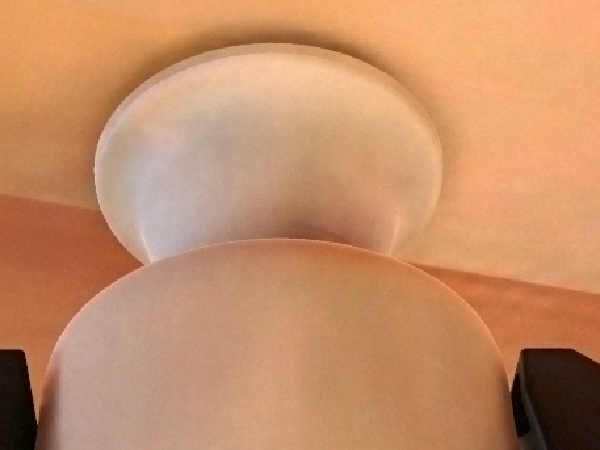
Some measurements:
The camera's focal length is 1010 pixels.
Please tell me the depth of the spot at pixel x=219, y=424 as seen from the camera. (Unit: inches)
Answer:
3.0 inches
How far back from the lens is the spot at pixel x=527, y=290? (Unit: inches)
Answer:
5.8 inches
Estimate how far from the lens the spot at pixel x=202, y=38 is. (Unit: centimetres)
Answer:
11.4 centimetres
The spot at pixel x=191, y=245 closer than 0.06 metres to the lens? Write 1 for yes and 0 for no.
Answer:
0
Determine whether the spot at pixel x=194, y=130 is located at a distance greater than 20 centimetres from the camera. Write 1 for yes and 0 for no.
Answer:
0
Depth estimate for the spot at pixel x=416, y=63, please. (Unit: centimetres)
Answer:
11.8 centimetres
